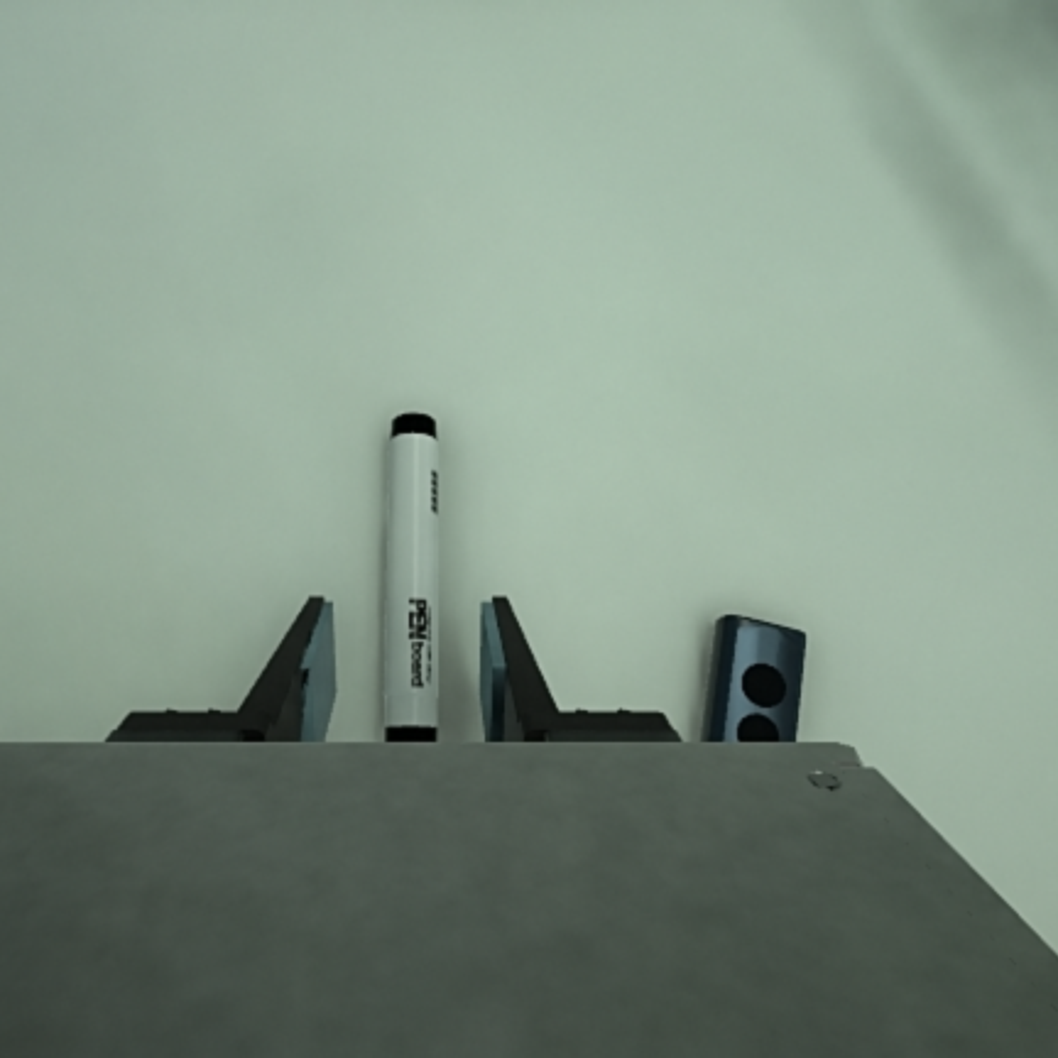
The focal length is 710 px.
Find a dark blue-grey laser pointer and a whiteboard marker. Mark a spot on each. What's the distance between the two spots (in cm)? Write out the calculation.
Dark blue-grey laser pointer: at (755, 672), depth ≈ 21.2 cm
Whiteboard marker: at (420, 598), depth ≈ 21.7 cm
Gap in the image plane ≈ 10.3 cm
Depth gap = 21.7 - 21.2 = 0.5 cm
Straight-line distance = √(gap in the image plane² + depth gap²) = √(10.3² + 0.5²) = 10.3 cm
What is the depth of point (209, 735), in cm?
12.3
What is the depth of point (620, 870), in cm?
9.0
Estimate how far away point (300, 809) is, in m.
0.10
